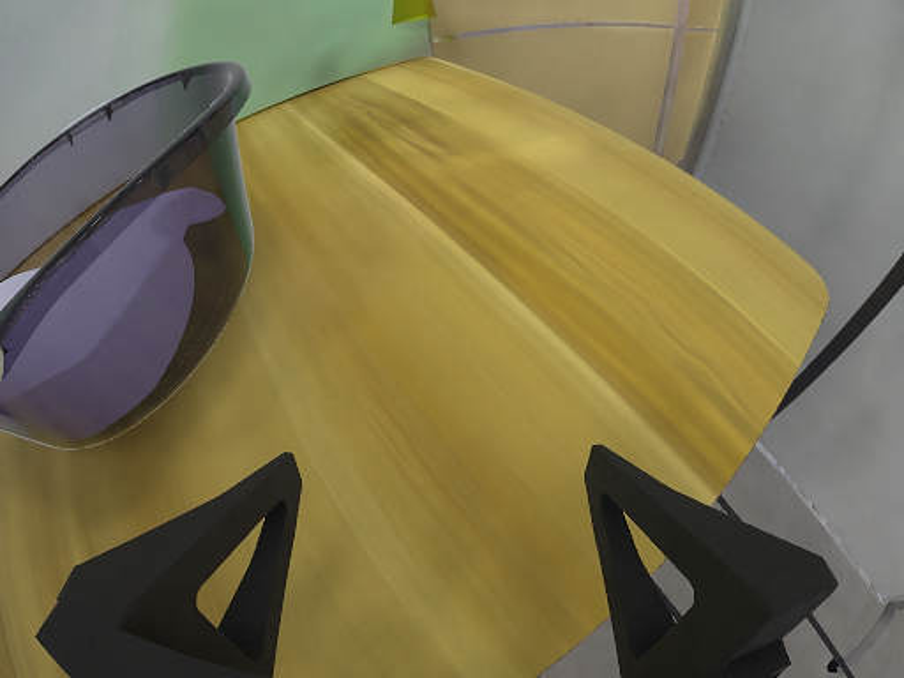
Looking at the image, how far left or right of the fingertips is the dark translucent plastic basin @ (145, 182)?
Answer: Left: 128mm.
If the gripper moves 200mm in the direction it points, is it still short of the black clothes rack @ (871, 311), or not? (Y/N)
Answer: N.
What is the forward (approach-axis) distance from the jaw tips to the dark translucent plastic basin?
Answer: 66mm.
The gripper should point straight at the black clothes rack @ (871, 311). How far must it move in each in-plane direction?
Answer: Right: 381mm; up: 6mm.
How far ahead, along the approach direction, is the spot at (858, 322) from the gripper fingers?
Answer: 131mm.
